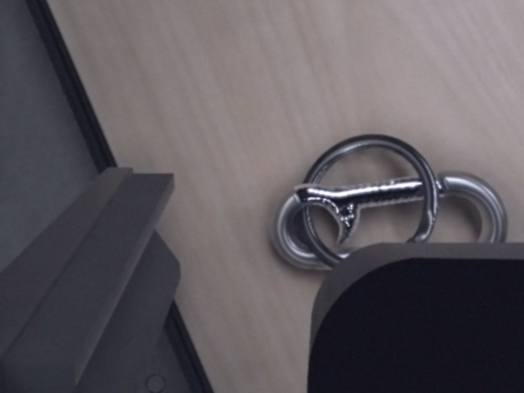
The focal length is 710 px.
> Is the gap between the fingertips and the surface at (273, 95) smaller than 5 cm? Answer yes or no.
Yes.
